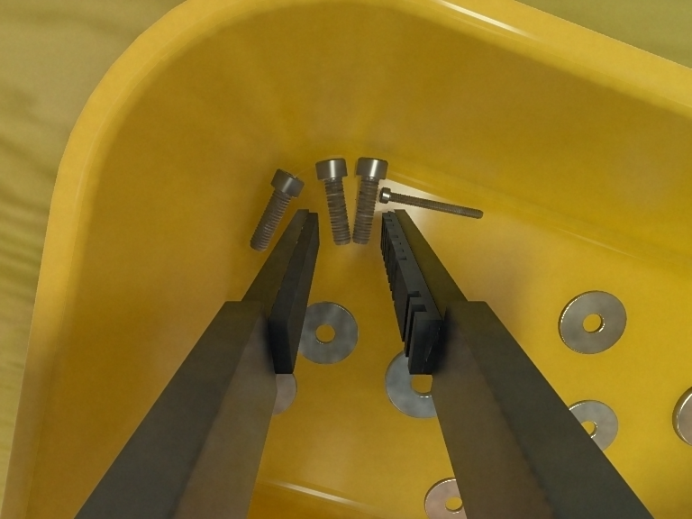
larger camera distance the spot at <365, 406> or the spot at <182, 264>	the spot at <365, 406>
farthest of the spot at <76, 502> and the spot at <338, 439>	the spot at <338, 439>
the dark grey bolt located at <283, 185> camera distance	0.09 metres
nearest to cam (the spot at <230, 218>|the spot at <167, 474>)	the spot at <167, 474>
the spot at <364, 258> distance from lens	0.11 metres
